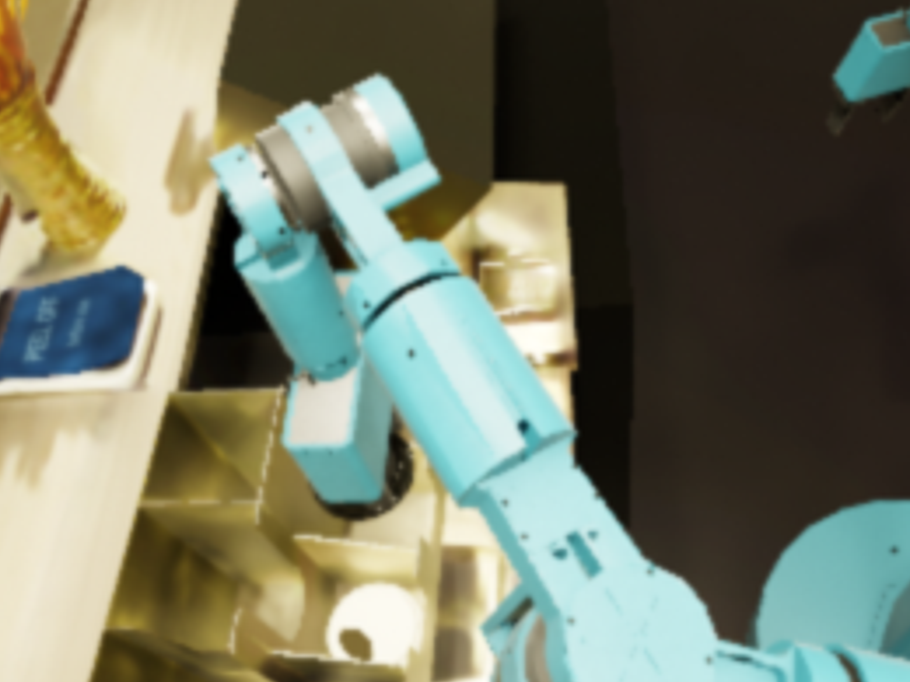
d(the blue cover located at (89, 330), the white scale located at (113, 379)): 3 inches
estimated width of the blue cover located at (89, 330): 6 inches
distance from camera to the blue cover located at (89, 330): 35 inches
